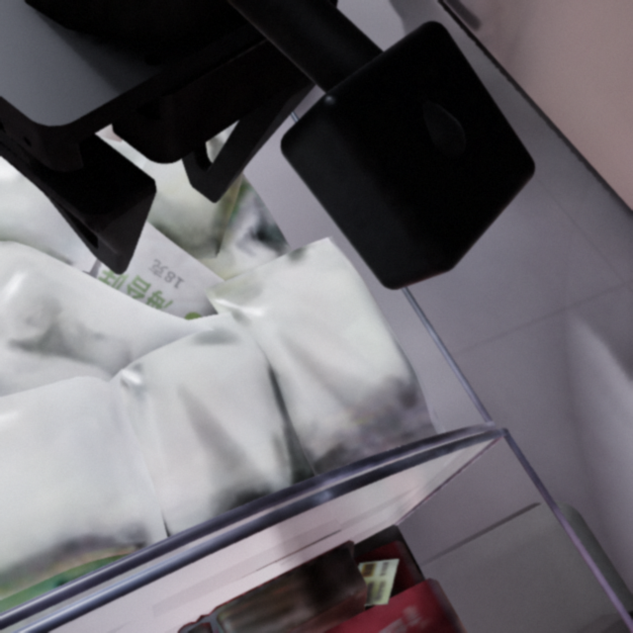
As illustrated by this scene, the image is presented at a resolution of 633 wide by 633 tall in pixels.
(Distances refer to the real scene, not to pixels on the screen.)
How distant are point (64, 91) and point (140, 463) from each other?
0.148 m

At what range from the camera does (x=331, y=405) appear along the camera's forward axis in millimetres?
259

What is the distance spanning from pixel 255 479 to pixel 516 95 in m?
1.769

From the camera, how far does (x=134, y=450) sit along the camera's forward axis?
9.05 inches

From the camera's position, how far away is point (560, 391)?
123.0 centimetres

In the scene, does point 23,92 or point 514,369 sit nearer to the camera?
point 23,92

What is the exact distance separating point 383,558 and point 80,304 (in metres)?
0.215

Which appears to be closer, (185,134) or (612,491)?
(185,134)

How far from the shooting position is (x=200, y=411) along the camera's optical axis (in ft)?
0.787

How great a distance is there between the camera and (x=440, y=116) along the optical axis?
11.8cm

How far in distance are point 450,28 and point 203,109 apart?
196.5 centimetres

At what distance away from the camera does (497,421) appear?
117.2cm

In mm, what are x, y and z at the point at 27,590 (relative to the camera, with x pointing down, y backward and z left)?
(98, -212, 104)

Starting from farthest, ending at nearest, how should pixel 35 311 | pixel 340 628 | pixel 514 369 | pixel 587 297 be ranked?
pixel 587 297 > pixel 514 369 > pixel 340 628 > pixel 35 311

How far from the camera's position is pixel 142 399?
238 mm

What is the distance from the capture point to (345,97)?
10.8cm

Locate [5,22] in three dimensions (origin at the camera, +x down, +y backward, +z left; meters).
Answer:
(-0.065, -0.131, 0.069)
